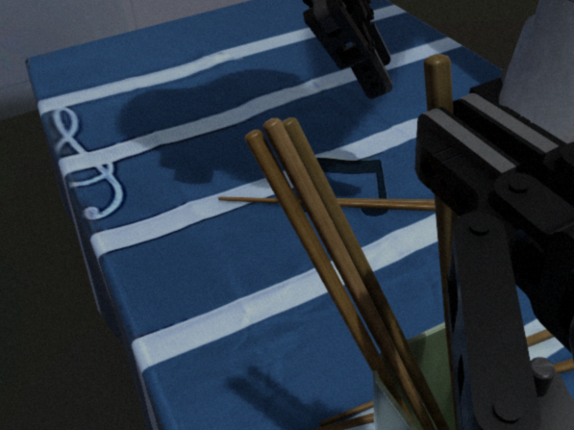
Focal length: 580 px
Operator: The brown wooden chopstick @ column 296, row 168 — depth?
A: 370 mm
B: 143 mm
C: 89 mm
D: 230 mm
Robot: D
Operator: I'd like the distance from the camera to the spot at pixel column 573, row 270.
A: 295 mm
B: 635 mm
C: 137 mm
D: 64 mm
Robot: C
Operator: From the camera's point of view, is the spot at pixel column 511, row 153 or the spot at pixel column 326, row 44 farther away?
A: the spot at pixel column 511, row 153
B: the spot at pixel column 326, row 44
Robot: B
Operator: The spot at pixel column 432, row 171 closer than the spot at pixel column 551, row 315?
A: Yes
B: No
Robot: B
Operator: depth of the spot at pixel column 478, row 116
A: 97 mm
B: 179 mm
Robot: B
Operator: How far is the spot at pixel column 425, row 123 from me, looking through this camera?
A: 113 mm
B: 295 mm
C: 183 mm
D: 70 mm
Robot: C
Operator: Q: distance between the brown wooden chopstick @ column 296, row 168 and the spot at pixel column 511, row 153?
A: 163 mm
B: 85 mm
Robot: B
